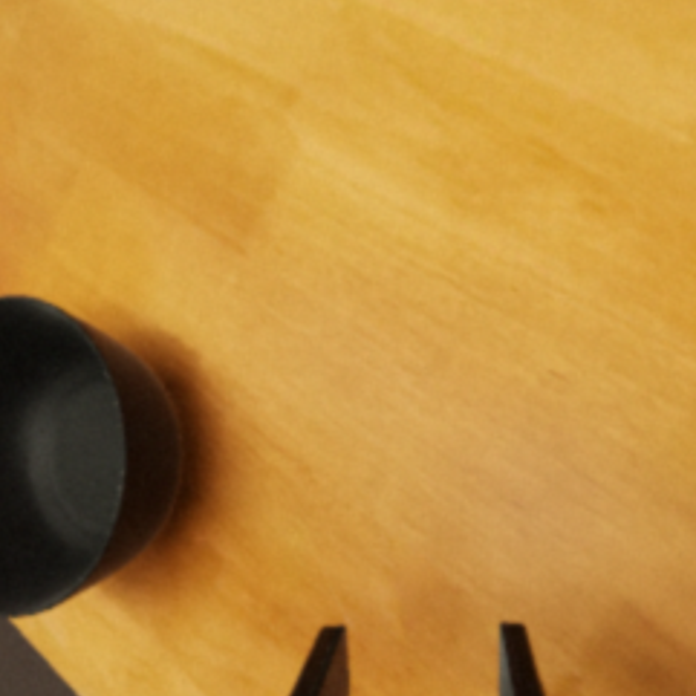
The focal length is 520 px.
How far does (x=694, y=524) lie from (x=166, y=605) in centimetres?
30.3

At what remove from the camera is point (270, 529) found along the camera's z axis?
0.974 ft

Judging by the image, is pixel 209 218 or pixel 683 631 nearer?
pixel 683 631

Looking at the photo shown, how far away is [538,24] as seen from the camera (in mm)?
278

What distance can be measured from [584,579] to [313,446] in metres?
0.159

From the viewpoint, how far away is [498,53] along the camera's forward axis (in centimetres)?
28.5

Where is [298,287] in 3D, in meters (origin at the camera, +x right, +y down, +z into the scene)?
(-0.020, -0.027, 0.318)

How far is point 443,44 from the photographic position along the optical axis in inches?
11.87

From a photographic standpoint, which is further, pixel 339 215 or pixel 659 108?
pixel 339 215

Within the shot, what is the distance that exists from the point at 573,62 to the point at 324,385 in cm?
19.9

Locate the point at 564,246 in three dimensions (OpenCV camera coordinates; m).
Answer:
(0.107, -0.045, 0.248)

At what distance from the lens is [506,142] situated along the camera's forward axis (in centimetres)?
27.3

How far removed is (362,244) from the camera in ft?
0.993

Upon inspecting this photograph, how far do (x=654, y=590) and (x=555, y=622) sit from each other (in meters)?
0.048

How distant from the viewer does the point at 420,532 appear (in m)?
0.253

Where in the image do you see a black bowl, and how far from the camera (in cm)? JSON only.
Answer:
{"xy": [15, 428], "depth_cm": 38.5}

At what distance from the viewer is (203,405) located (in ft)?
1.101

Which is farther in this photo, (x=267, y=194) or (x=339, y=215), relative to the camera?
(x=267, y=194)
